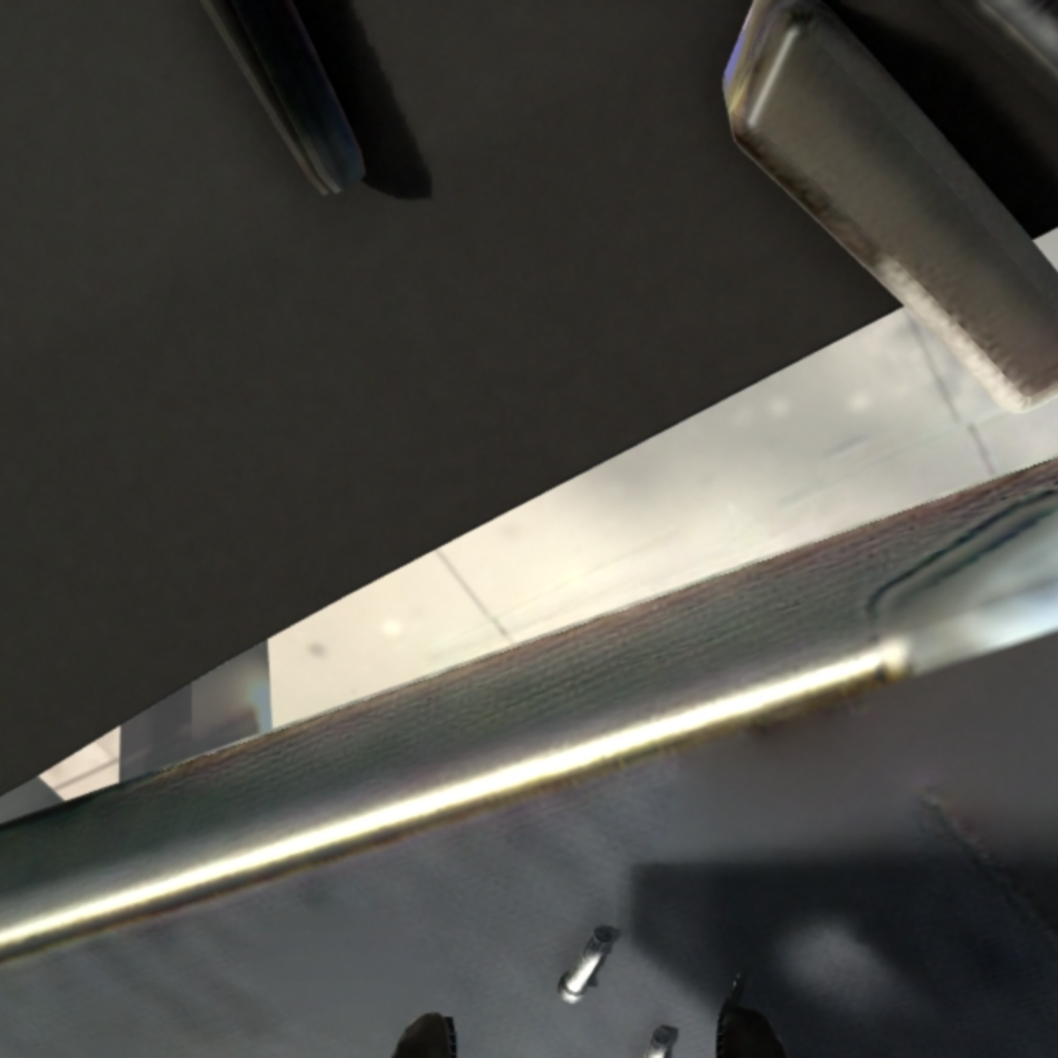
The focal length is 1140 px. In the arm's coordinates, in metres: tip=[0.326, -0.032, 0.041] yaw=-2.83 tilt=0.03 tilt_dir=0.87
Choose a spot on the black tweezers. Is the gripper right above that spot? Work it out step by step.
Black tweezers: pixel (280, 53)
Going straight down, the gripper lands at: (605, 842)
Error right in the image ≈ -0.030 m
Error up in the image ≈ 0.076 m
Image right, in the arm's axes = (cos(yaw), sin(yaw)) = (cos(-2.83), sin(-2.83)) = (-0.952, -0.307)
Image up, in the arm's axes = (-sin(yaw), cos(yaw)) = (0.307, -0.952)
Move = error right * image right + error up * image up = -0.030 * (-0.952, -0.307) + 0.076 * (0.307, -0.952) = (0.052, -0.063) m
New position = tip + move = (0.326, -0.032) + (0.052, -0.063) = (0.378, -0.095) m
Length of the move = sqrt(0.052^2 + (-0.063)^2) = 0.082 m
Lined up (within 0.02 m)? 0.082 >= 0.02, so no
